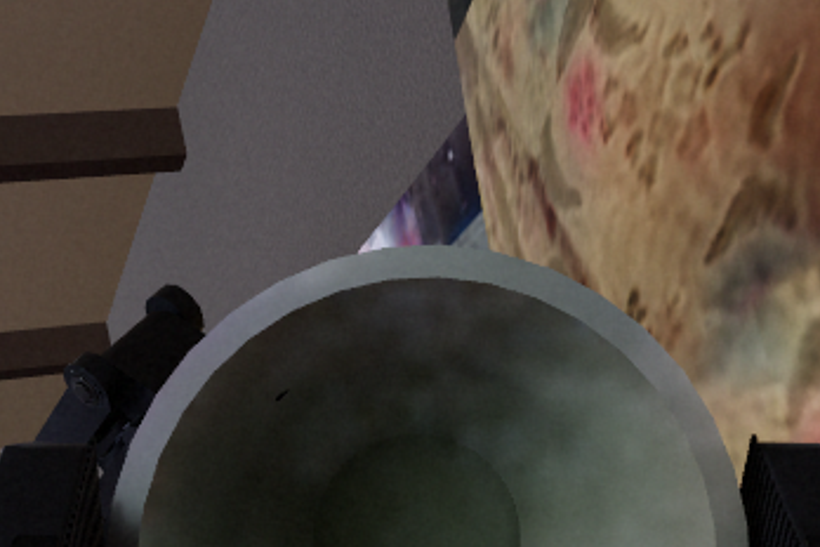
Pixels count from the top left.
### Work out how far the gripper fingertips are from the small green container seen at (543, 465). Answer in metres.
0.022 m

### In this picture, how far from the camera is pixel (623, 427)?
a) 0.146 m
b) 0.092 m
a

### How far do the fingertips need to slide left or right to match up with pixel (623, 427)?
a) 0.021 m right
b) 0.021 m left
a

